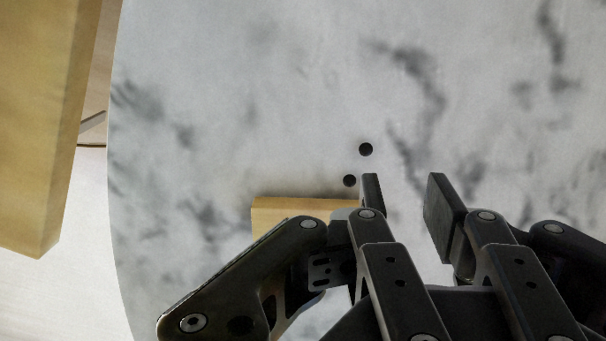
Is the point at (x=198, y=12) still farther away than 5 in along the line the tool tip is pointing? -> Nope.
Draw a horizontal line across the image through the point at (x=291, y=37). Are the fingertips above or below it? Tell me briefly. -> In the image, the fingertips are below the point at (x=291, y=37).
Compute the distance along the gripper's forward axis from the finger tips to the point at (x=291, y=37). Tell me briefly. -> Close to 2.3 in.
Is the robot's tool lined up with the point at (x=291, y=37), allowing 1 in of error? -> Nope.
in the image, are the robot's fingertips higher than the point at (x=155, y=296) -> Yep.
